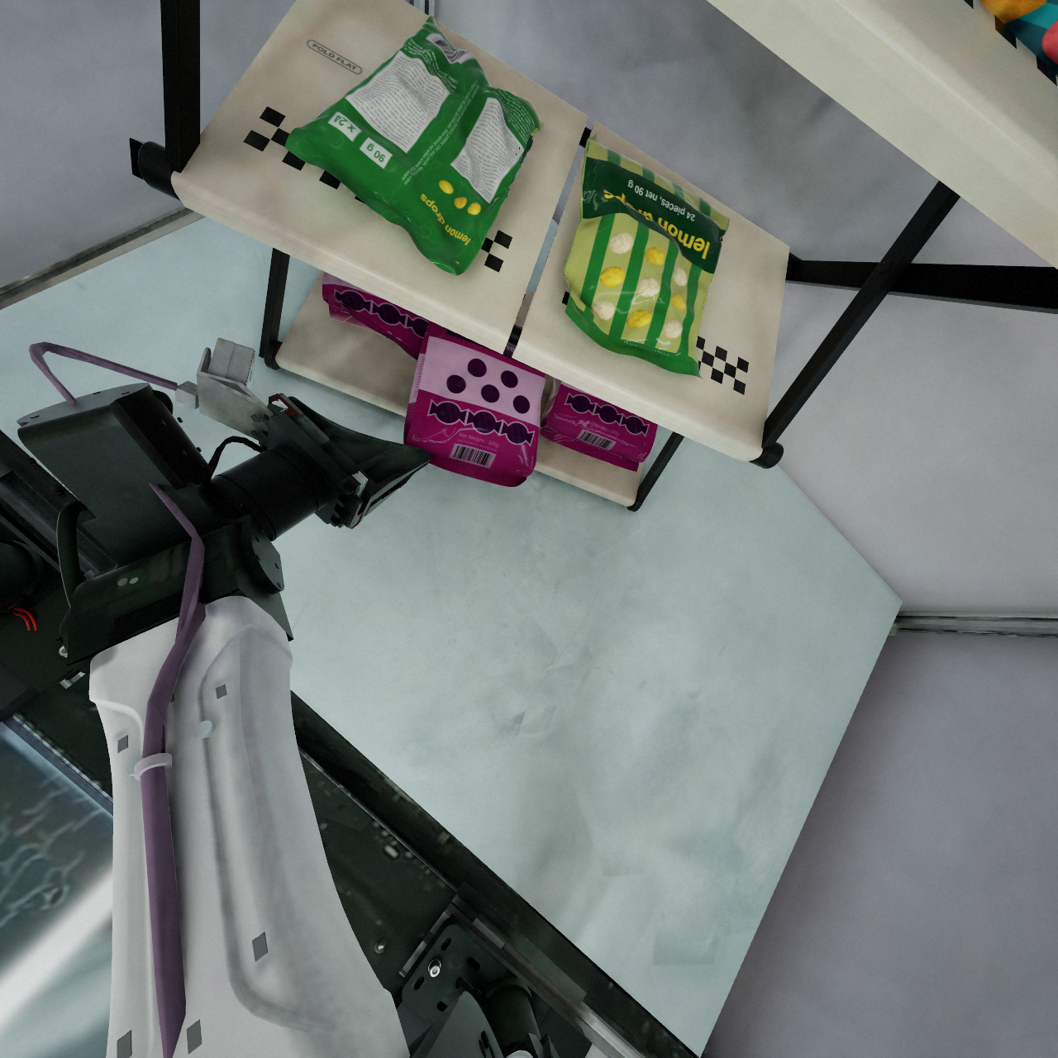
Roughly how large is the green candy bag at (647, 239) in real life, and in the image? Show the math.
True span ≈ 14.5 cm
Endpoints: (627, 355), (659, 175)
Span in pixels = √((659 - 627)² + (355 - 175)²) = 183 px
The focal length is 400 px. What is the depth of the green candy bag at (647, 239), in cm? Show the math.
Distance from the camera = focal length × true span / span in pixels = 400 × 14.5 / 183 = 31.7 cm
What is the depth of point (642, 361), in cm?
33.5
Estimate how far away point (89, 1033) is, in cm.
32.5
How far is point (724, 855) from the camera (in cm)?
51.8
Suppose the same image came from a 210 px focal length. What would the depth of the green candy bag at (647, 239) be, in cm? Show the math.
Distance from the camera = focal length × true span / span in pixels = 210 × 14.5 / 183 = 16.6 cm
